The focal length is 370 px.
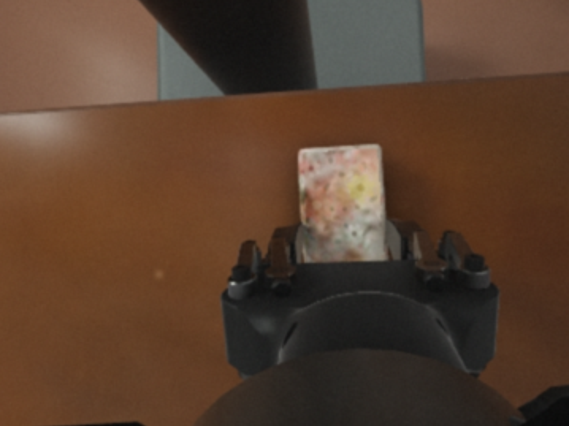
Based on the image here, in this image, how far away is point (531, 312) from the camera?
0.778 ft

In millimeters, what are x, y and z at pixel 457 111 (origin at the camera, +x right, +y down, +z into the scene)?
(123, -71, 244)

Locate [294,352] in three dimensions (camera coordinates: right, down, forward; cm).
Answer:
(0.4, 3.2, 8.9)

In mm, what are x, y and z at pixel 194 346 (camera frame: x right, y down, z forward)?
(-58, 91, 270)

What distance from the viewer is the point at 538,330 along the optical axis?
0.776 ft

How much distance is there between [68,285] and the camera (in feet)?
0.931

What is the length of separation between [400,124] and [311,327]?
197mm

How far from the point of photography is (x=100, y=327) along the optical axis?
28.0 cm

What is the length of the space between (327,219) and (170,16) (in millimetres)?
171

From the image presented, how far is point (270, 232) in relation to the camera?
0.863ft

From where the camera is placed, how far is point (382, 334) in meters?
0.078

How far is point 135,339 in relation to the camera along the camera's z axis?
10.89 inches

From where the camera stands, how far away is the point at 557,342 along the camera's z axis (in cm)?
23.5

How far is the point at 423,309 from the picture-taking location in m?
0.095

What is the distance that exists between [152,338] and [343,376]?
0.836 ft
